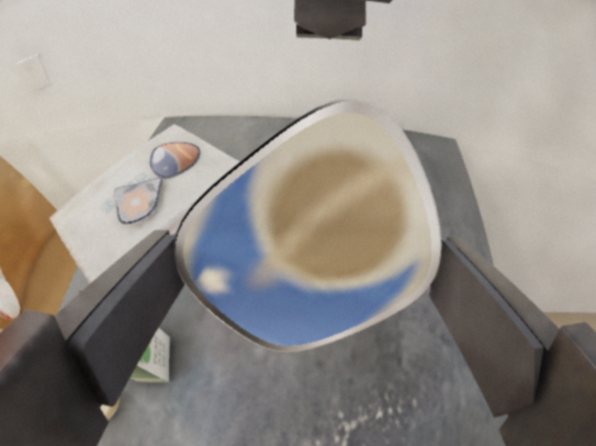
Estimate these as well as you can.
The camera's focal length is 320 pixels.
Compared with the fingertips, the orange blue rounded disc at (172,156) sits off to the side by 17.1 centimeters to the left.
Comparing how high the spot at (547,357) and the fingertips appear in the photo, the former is lower.
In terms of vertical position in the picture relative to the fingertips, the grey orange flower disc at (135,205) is further up.
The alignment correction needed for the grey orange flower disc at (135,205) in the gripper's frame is 19.5 centimeters to the left and 5.9 centimeters down.
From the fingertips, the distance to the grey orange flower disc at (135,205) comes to 32.4 centimeters.
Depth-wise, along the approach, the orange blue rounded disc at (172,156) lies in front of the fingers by 32.3 centimeters.
